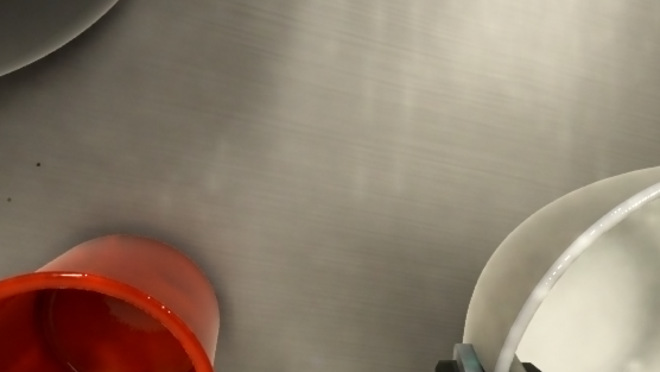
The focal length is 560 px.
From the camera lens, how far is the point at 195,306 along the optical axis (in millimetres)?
214

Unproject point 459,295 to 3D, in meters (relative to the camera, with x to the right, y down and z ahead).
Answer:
(0.066, 0.056, 0.270)

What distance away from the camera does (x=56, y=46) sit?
20.2cm

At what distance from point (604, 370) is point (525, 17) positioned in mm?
157

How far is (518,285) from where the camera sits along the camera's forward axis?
0.136 m

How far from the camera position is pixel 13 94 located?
240 millimetres

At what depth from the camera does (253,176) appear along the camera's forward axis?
0.253 metres

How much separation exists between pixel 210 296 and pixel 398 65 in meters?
0.131

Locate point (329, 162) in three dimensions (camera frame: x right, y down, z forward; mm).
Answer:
(1, -9, 255)

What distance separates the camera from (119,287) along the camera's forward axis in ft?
0.571

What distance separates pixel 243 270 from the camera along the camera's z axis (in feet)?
0.849

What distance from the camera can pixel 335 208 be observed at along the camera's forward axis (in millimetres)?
259

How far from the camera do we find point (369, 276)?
0.265 metres

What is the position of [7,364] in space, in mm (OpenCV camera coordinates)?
(-125, 71, 222)

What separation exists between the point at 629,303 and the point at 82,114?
23.6 cm
